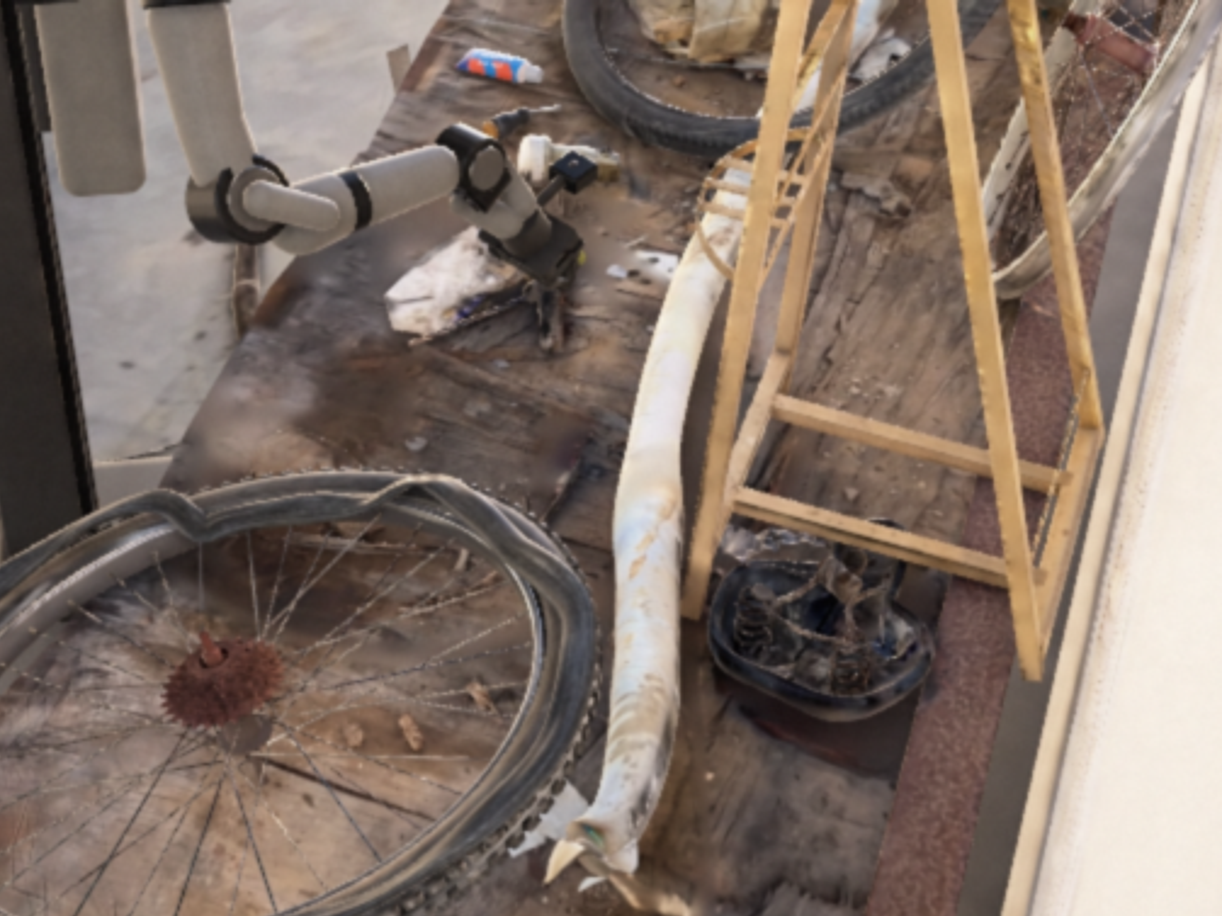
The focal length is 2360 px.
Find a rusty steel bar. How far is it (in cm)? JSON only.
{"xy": [938, 747], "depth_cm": 218.7}
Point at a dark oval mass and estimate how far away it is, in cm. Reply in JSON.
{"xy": [805, 647], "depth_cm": 232.9}
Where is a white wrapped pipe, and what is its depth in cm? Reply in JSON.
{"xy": [637, 737], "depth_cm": 207.4}
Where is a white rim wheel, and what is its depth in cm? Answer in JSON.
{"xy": [1087, 27], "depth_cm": 254.4}
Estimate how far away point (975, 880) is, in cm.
305.0
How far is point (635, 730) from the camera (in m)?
2.079
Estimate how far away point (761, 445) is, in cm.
253.6
